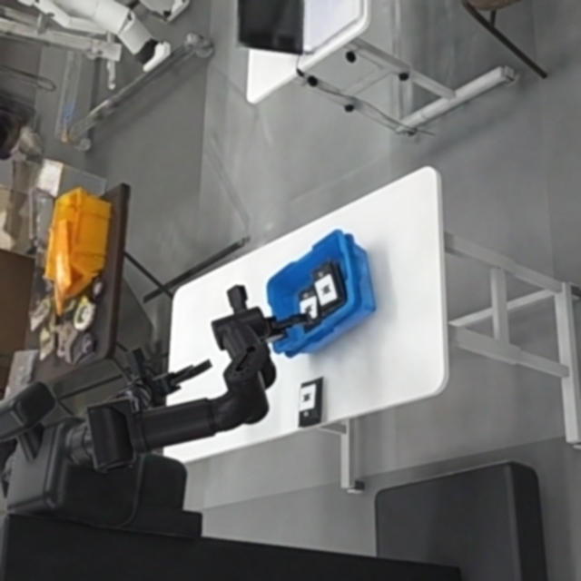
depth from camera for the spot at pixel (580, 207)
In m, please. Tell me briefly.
3.16 m.
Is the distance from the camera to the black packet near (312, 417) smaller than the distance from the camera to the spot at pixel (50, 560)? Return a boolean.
false
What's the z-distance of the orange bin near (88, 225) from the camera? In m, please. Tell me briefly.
3.95 m.
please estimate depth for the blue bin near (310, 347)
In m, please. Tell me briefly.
Roughly 2.75 m.
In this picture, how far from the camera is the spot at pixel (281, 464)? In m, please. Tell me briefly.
Approximately 3.99 m.
